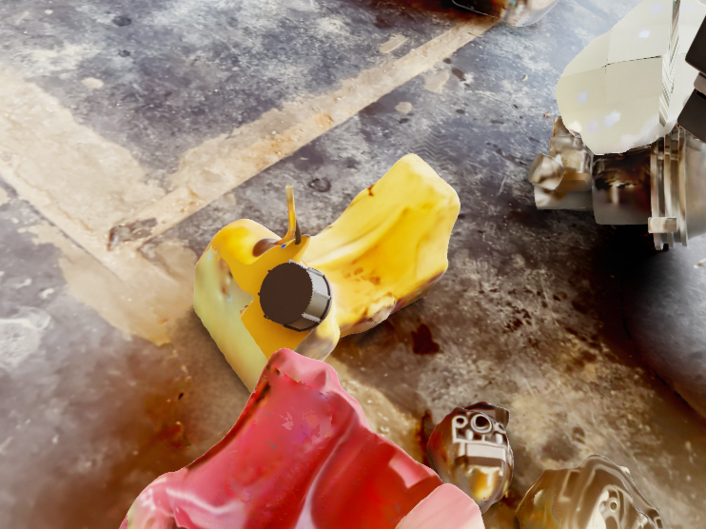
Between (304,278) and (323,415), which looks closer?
(323,415)

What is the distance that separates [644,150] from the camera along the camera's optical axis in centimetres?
81.9

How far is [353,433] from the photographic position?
57.8 cm

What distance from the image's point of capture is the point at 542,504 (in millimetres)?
627

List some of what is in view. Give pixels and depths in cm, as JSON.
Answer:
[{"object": "carburettor", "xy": [488, 460], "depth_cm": 64.2}]

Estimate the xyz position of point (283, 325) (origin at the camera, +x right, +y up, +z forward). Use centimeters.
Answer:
(-4.8, -4.2, 60.0)

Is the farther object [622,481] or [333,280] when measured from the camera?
[333,280]

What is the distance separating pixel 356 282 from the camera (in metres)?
0.734

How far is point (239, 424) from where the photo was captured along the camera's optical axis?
0.564 metres

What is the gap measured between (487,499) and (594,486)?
0.252ft

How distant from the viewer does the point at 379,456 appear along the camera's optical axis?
1.932 ft

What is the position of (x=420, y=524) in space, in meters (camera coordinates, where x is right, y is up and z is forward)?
(0.038, -0.146, 0.488)

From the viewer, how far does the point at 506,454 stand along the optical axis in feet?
2.139

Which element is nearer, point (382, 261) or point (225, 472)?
point (225, 472)

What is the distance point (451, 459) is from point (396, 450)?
0.239 ft

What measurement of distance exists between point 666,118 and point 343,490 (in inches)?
17.92

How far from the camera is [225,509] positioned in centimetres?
56.8

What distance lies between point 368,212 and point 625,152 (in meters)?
0.256
